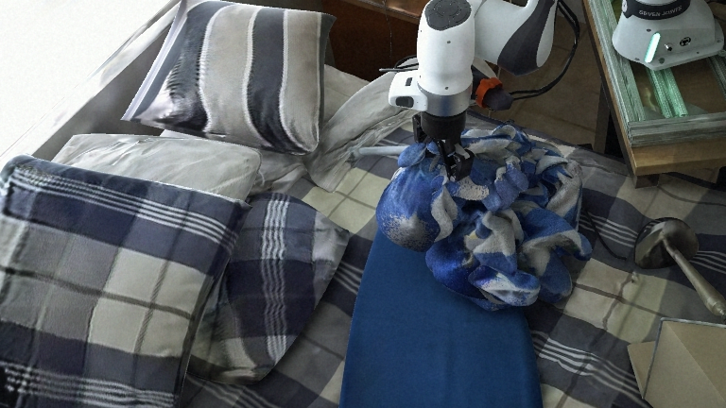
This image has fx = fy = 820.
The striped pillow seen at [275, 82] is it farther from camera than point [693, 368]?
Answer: Yes.
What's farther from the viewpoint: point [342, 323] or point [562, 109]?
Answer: Point [562, 109].
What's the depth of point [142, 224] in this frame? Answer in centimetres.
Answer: Point [142, 224] sits about 140 centimetres away.
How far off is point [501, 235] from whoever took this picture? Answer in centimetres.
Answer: The depth is 148 centimetres.
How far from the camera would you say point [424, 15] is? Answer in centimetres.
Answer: 123 centimetres from the camera.
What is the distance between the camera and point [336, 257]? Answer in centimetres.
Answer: 162 centimetres from the camera.
